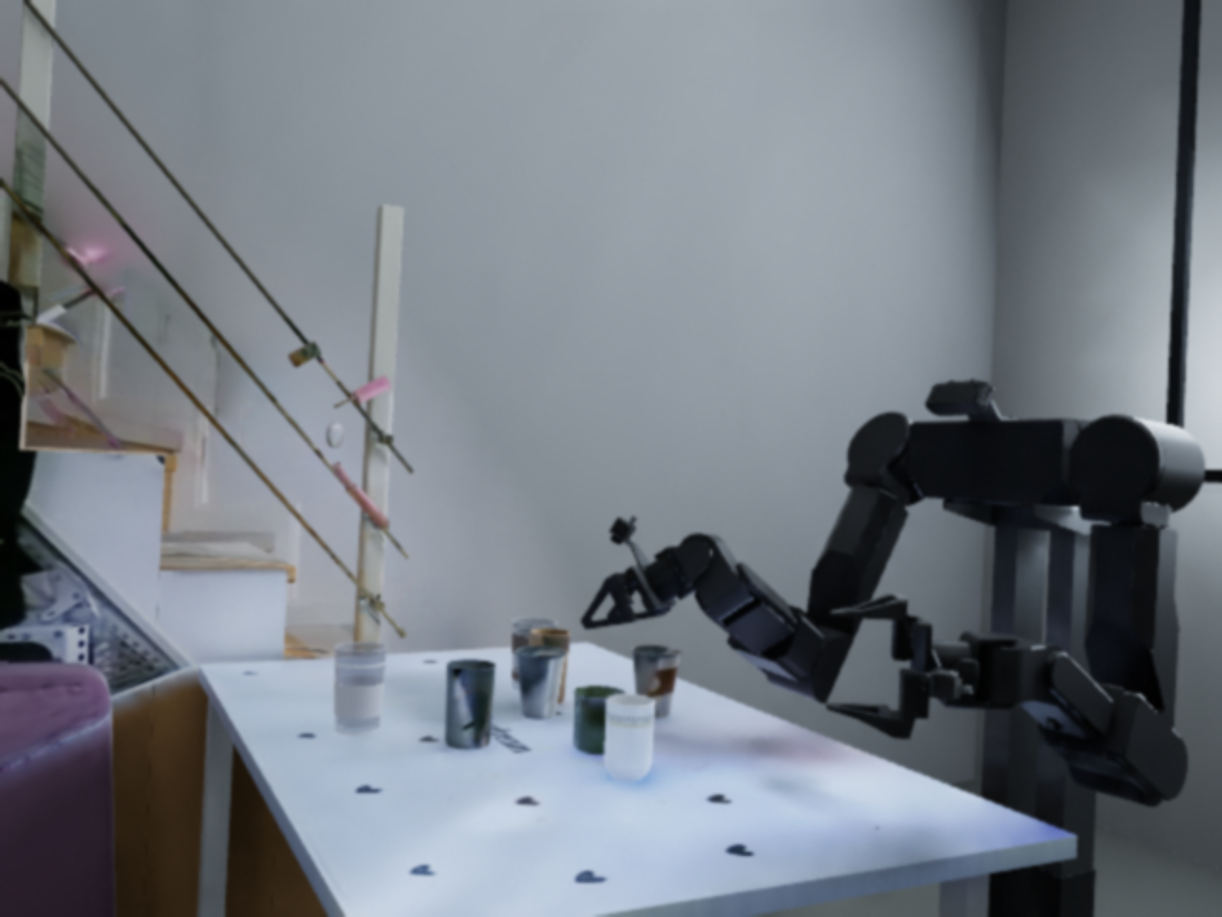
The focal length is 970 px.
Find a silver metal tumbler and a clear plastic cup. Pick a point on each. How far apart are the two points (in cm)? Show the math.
Silver metal tumbler: at (535, 692), depth ≈ 150.7 cm
Clear plastic cup: at (363, 669), depth ≈ 137.7 cm
Offset across the image ≈ 24.3 cm
Depth offset = 150.7 − 137.7 = 13.0 cm
Distance = √(offset across the image² + depth offset²) = √(24.3² + 13.0²) = 27.6 cm
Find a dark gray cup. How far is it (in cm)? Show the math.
Pixel: (470, 677)
Edges: (467, 748), (471, 659)
Size in the image = √((471 − 467)² + (748 − 659)²) = 89 px
Actual size ≈ 12.8 cm
Depth = focal length × actual size / size in the image = 970 × 12.8 / 89 = 139.5 cm
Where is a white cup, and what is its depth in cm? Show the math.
Pixel: (625, 728)
Edges: (630, 693), (630, 781)
Size in the image = 781 − 693 = 88 px
Actual size ≈ 11.2 cm
Depth = focal length × actual size / size in the image = 970 × 11.2 / 88 = 123.5 cm
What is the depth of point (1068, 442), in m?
1.27
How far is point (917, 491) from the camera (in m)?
1.54
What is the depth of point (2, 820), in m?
1.51
